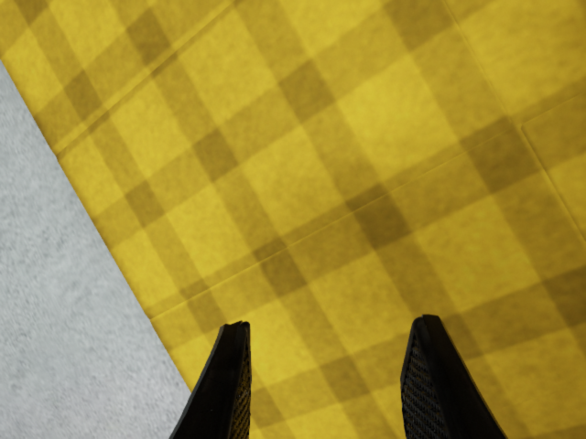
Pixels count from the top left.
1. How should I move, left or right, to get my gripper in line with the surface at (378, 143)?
The surface at (378, 143)? right.
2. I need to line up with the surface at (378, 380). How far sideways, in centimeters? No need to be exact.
Close to 2 cm to the right.
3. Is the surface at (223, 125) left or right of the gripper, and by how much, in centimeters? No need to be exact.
Probably 3 cm to the left.
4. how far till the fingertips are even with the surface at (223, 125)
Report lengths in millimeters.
98 mm from the fingertips.
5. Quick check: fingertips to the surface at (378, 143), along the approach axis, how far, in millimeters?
Roughly 74 mm.
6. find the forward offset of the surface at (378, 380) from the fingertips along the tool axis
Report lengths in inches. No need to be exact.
About 2 in, forward only.
